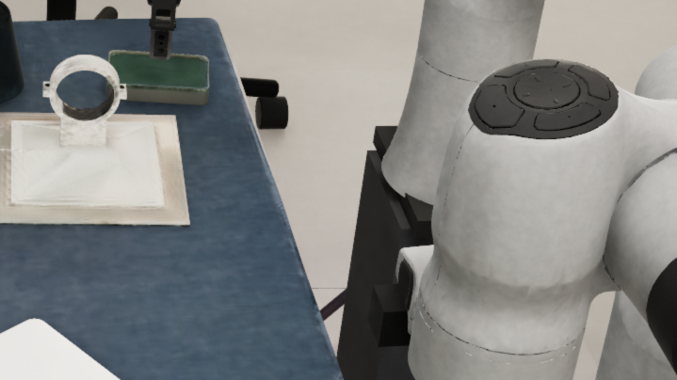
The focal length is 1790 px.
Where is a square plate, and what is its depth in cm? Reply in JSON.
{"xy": [113, 184], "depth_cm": 172.7}
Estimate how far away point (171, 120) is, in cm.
185.5
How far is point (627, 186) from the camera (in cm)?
89.7
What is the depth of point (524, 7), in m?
1.641
